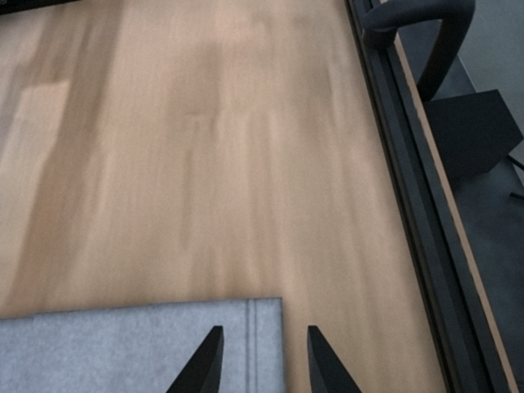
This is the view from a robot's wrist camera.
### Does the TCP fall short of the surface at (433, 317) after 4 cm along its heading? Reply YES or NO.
NO.

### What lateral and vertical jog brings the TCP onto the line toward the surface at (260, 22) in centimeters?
0.6 cm left and 12.6 cm up, roughly.

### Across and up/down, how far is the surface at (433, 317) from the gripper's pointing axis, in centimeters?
You'd move 8.3 cm right and 1.5 cm down.

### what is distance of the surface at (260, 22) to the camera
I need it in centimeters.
26.7 cm, roughly.

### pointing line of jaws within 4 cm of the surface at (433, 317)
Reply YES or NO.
NO.

